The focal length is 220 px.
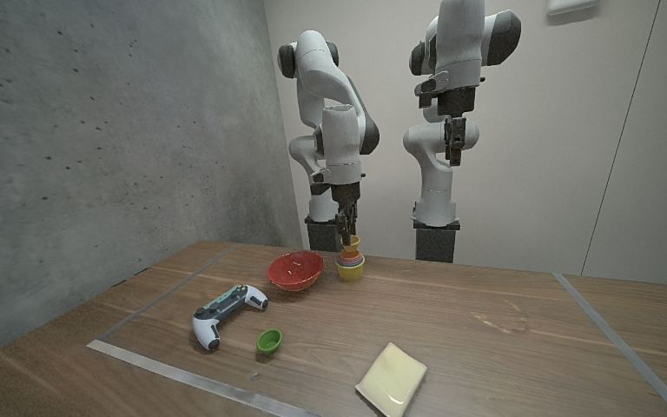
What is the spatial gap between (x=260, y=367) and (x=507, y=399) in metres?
0.407

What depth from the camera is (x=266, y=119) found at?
4.711ft

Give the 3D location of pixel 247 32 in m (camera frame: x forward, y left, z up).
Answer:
(1.266, 0.495, 1.017)

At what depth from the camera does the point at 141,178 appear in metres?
0.787

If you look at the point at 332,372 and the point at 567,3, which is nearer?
the point at 332,372

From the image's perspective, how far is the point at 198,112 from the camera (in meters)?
0.987

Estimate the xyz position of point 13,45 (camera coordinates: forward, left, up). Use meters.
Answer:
(0.531, 0.776, 0.395)

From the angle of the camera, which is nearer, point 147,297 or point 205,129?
point 147,297

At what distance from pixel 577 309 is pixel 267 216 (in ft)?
4.581

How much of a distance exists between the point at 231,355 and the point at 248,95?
130.9cm

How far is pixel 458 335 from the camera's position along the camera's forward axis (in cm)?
43.5

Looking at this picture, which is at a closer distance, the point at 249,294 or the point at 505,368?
the point at 505,368

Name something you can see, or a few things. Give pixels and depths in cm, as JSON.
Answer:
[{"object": "green stacking cup", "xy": [271, 342], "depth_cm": 45.8}, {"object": "red bowl", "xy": [287, 268], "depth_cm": 68.1}]

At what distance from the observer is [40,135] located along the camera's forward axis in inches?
22.50

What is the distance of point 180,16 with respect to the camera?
902 millimetres

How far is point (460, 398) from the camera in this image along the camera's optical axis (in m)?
0.337

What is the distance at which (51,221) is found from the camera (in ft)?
1.943

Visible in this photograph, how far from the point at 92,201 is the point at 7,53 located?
0.382m
